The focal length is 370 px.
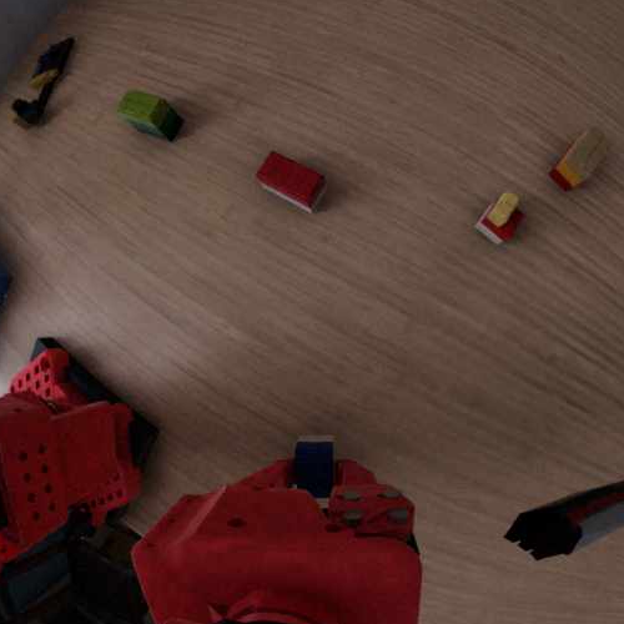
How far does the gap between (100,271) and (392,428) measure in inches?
7.63

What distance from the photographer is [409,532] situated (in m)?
0.073

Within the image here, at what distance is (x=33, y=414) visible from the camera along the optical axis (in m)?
0.107

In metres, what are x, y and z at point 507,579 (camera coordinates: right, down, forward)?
(0.120, 0.181, 0.173)

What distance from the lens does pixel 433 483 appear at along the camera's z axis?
0.180 meters

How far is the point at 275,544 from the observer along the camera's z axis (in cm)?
6.3

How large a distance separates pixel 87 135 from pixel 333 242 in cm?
19.5

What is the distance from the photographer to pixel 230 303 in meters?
0.193

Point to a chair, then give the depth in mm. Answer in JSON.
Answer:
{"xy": [107, 583], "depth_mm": 687}

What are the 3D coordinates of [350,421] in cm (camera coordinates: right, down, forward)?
(1.9, 5.7, 18.6)

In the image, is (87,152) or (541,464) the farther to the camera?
(87,152)

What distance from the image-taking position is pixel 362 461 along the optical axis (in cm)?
18.5

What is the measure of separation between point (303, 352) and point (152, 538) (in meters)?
0.127

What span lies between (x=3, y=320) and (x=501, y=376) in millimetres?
341

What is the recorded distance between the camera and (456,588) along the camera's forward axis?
0.177 metres

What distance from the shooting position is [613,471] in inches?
6.53

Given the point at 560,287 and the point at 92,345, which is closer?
the point at 560,287
